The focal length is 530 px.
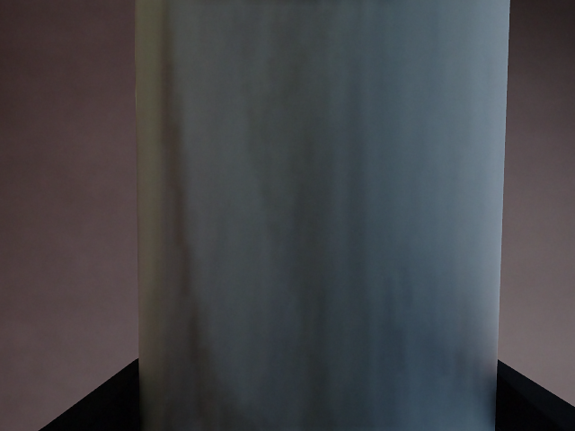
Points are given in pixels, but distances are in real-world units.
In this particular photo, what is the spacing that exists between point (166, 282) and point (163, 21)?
0.04 m

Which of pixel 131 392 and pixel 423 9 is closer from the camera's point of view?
pixel 423 9

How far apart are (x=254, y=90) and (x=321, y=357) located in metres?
0.04

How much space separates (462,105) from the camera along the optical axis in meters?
0.07

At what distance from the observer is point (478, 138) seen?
75 mm

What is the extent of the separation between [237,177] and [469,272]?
0.04 meters

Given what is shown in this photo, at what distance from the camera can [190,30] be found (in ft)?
0.24

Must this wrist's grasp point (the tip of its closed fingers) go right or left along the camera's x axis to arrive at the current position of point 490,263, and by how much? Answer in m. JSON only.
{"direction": "right", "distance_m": 0.025}

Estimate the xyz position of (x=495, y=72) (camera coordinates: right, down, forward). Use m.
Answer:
(0.030, -0.021, 0.078)

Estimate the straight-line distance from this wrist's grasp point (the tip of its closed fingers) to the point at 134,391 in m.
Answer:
0.04

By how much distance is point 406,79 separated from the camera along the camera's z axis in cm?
6.8

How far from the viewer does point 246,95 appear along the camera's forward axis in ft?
0.23

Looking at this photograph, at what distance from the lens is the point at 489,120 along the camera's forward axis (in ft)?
0.25

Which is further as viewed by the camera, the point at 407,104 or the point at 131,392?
the point at 131,392

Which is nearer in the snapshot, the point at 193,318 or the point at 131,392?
the point at 193,318

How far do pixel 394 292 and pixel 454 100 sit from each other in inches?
1.06

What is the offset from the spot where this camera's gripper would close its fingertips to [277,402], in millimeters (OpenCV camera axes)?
(-7, -10, -41)

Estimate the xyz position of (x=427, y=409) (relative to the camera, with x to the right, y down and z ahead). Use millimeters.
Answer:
(19, 26, 73)

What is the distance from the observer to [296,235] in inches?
2.69

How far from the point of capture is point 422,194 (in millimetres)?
70

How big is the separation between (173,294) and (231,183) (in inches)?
0.76

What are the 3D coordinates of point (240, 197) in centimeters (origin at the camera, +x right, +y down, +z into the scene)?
(-0.6, -0.2, 7.0)

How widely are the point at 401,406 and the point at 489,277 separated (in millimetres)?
24

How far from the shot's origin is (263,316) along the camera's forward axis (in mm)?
70
